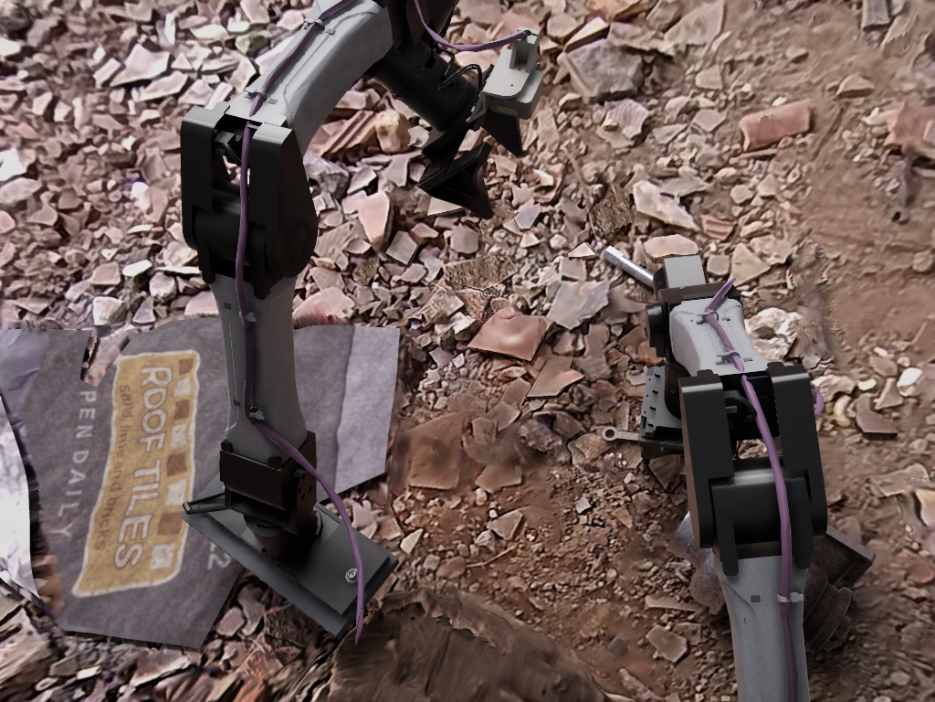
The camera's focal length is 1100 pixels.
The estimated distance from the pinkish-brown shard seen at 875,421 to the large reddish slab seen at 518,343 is 0.41m.
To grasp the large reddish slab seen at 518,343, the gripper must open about 0.08m.
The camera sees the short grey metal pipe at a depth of 1.36m.
